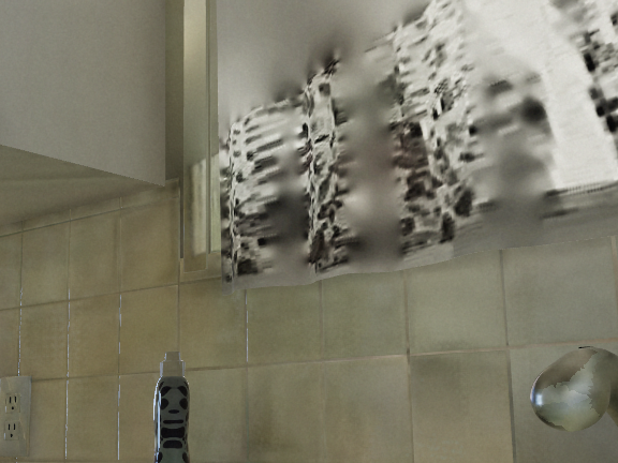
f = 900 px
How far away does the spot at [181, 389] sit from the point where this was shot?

93.2 cm

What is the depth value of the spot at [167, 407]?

92.2 cm

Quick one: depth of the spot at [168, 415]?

92.1 cm

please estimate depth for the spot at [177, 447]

91.9 cm

